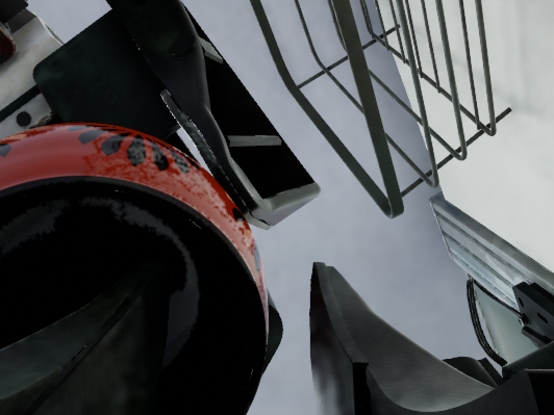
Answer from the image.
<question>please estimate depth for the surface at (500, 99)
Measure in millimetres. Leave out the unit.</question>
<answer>483</answer>
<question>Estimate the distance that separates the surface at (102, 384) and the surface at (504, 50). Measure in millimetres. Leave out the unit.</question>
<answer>412</answer>
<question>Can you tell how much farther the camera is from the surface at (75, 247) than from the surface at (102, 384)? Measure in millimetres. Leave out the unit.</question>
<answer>74</answer>
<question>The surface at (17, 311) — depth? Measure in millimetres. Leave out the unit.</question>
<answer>169</answer>
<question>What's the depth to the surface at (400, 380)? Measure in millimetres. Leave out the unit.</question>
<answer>78</answer>
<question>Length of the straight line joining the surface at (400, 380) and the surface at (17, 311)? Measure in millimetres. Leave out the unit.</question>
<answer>124</answer>
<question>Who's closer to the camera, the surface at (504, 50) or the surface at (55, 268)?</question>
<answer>surface at (55, 268)</answer>
